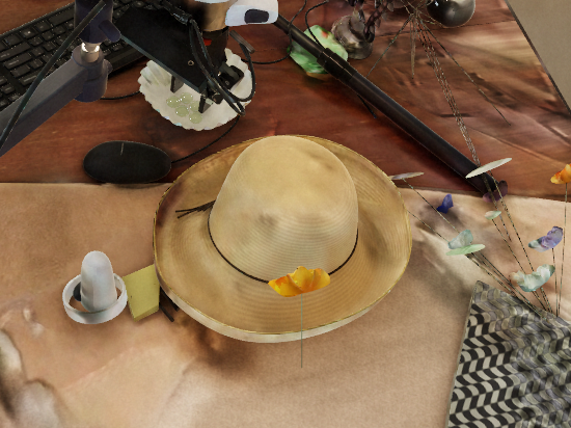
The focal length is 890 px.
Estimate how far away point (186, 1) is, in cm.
103.2
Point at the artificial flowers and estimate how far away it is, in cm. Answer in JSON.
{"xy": [461, 242], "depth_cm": 106.0}
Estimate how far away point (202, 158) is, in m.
1.20
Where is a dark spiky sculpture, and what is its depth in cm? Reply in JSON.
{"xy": [361, 43], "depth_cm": 133.0}
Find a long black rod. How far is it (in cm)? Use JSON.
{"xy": [341, 65], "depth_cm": 126.9}
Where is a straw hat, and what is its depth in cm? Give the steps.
Position in the image: (207, 262)
Opposite edges: (153, 263), (407, 212)
Size in the image = √((407 − 153)² + (263 − 212)²) = 259 px
True size ≈ 32.4 cm
Distance = focal length × true size / size in the image = 890 × 32.4 / 259 = 111.3 cm
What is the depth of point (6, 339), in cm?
102.0
